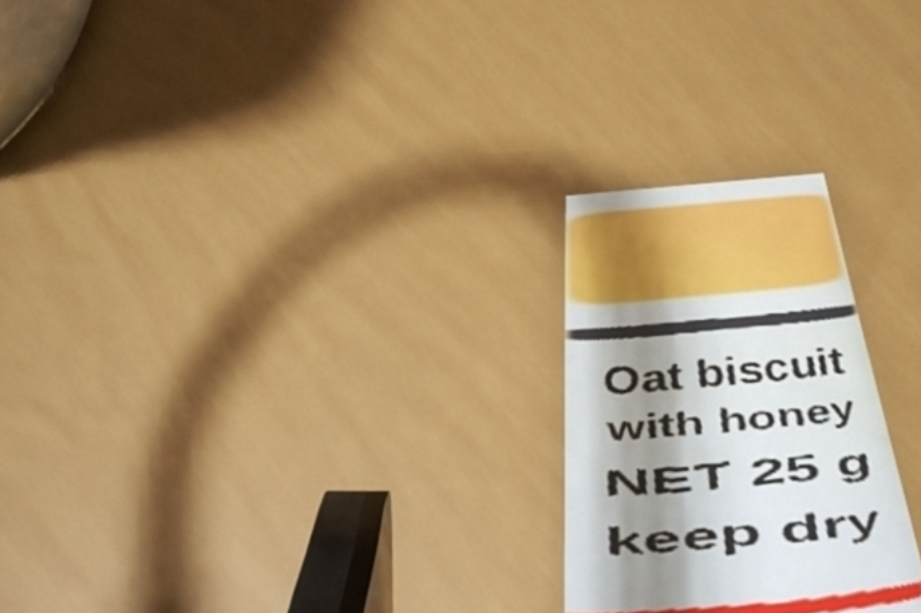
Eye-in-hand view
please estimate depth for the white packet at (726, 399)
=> Somewhere near 21.7 cm.
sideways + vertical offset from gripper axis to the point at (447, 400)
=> The gripper should go 4.6 cm to the left and 2.0 cm down.
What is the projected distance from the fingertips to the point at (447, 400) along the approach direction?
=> That'd be 10.6 cm.
